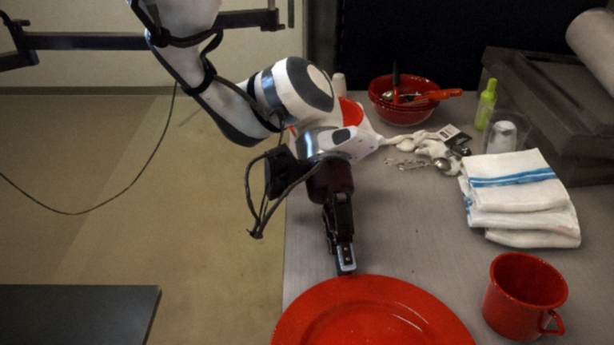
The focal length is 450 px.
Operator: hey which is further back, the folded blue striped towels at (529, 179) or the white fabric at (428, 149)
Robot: white fabric
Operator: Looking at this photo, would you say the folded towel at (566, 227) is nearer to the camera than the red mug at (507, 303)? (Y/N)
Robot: N
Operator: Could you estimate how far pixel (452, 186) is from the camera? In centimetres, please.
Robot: 84.6
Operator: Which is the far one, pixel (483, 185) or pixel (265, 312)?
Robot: pixel (265, 312)
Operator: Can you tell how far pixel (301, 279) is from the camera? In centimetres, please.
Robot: 66.5
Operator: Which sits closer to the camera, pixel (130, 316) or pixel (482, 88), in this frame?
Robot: pixel (130, 316)
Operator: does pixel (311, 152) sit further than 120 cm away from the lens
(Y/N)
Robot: N
